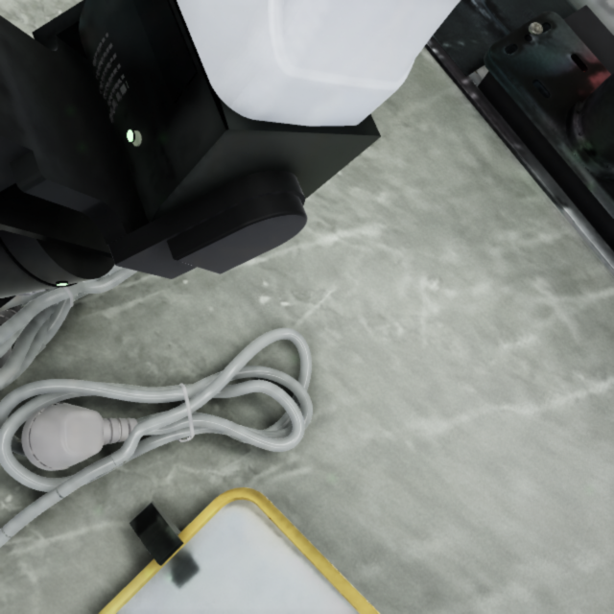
> Looking at this photo, what's the depth of the spot at pixel (325, 446), in mm? Leave out the unit.
360
> Judging from the image, how far is the spot at pixel (198, 32) from the spot at pixel (178, 195), in mm? Leave out the unit.
41
> Find the distance between the spot at pixel (421, 593) and the camera. Answer in mm. Leave out the unit.
349
> Is it the case that the spot at pixel (198, 32) lies farther from the camera than the spot at pixel (109, 379)? Answer yes or no.
No.
